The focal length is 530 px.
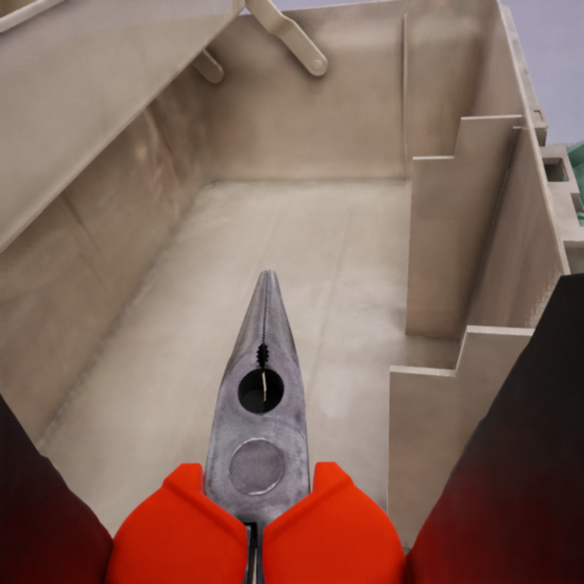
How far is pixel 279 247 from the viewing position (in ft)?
1.066

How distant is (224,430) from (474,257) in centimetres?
15.4

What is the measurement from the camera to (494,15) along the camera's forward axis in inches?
10.79

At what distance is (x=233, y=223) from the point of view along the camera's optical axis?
13.92 inches

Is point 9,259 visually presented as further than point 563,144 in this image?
No

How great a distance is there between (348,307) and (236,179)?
16.3cm

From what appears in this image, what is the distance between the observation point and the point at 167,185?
350 millimetres

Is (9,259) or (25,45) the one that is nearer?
(25,45)

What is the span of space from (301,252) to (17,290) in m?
0.155

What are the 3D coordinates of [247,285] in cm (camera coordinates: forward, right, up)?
(30.2, -2.6, 0.4)

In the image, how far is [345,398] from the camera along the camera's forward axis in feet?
0.765

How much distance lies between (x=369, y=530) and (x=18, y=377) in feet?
0.662

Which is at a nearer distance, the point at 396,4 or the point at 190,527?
the point at 190,527

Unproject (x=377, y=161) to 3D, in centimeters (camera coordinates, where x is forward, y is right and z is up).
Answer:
(35.8, 5.8, 8.9)

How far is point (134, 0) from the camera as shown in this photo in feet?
0.627

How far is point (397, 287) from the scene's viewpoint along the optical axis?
11.14 inches

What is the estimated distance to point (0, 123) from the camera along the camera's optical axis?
135 millimetres

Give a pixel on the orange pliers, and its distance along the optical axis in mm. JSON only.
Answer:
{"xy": [255, 461], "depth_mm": 90}
